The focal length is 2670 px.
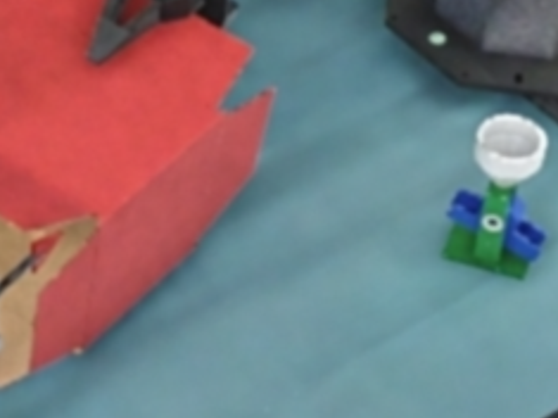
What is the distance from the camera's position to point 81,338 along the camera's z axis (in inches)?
70.34

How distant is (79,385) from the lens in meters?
1.781

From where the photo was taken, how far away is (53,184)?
1712mm

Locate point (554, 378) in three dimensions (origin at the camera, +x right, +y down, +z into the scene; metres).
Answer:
(0.186, 0.115, 1.821)

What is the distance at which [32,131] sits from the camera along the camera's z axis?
1.744 meters

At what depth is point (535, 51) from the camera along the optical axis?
2004 mm

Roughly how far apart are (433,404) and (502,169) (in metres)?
0.167

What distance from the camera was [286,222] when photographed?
1908 mm

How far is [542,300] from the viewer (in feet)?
6.145

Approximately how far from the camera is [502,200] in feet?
6.065

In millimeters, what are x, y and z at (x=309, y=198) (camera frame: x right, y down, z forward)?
(22, -8, 1927)

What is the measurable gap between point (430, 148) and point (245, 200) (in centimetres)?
15.1

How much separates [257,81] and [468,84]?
0.521ft

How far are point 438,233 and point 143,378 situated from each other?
25.6cm
